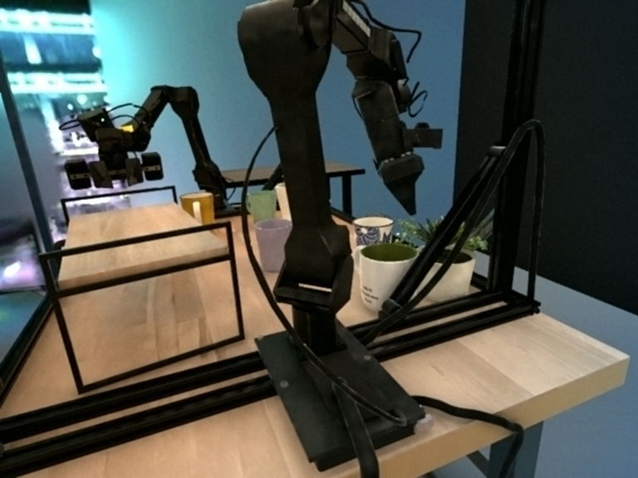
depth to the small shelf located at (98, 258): 50.1 centimetres
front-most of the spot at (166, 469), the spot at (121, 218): the spot at (166, 469)
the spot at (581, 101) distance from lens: 202.5 centimetres
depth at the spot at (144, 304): 69.6 centimetres
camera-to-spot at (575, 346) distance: 51.6 centimetres
